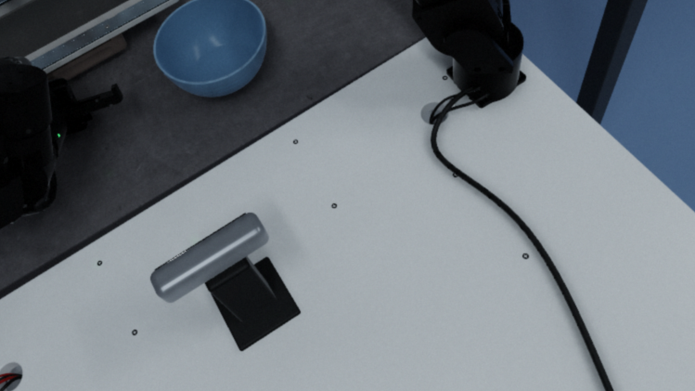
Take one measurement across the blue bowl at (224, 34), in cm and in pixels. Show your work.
Real span ≈ 12.1 cm
Edge pixels: (153, 45), (266, 45)
Span in pixels = 266 − 153 = 113 px
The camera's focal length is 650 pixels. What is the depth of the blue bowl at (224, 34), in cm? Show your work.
Depth = focal length × real span ÷ span in pixels = 650 × 12.1 ÷ 113 = 69.6 cm
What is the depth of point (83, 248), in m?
0.63
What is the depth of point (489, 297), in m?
0.52
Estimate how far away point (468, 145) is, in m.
0.59
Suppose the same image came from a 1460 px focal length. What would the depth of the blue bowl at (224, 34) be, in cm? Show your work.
Depth = focal length × real span ÷ span in pixels = 1460 × 12.1 ÷ 113 = 156.3 cm
